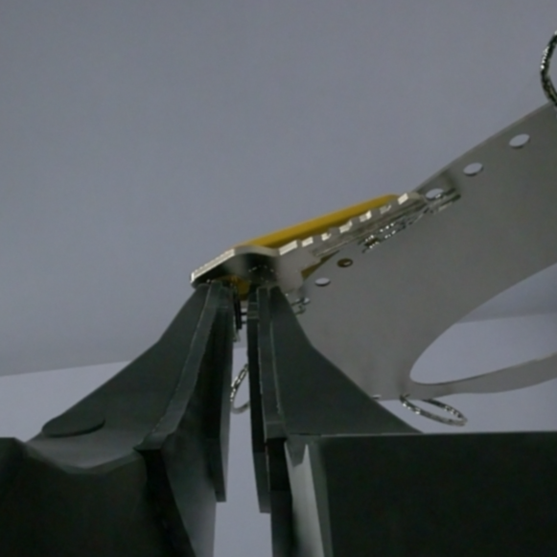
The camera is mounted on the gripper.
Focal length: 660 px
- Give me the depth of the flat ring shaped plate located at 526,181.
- 13.5 centimeters
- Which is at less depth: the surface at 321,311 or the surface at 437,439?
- The surface at 437,439
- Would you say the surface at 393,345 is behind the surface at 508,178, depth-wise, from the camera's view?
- Yes
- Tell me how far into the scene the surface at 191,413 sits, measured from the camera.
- 8.8 centimeters
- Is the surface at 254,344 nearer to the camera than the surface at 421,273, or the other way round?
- The surface at 254,344
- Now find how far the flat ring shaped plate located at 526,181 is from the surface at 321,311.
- 6.2 centimeters
